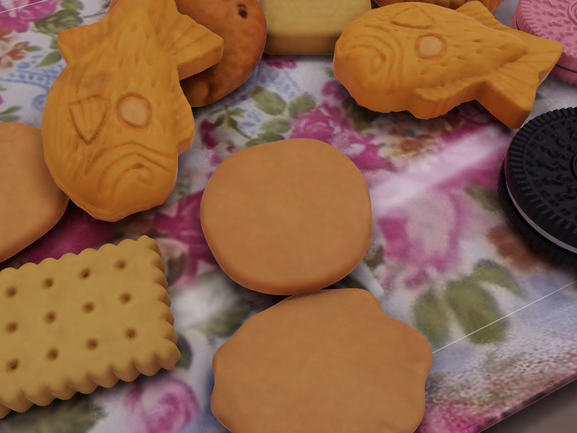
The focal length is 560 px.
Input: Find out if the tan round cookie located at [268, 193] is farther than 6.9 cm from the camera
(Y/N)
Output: Y
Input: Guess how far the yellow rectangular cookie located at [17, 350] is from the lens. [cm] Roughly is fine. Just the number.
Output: 12
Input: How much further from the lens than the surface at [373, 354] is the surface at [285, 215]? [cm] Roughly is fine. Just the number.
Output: 2
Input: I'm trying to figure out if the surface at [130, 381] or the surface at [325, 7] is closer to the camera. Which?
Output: surface at [130, 381]
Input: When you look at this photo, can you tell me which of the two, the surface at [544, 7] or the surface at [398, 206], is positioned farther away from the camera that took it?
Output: surface at [544, 7]
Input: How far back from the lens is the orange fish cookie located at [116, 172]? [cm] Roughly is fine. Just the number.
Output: 13
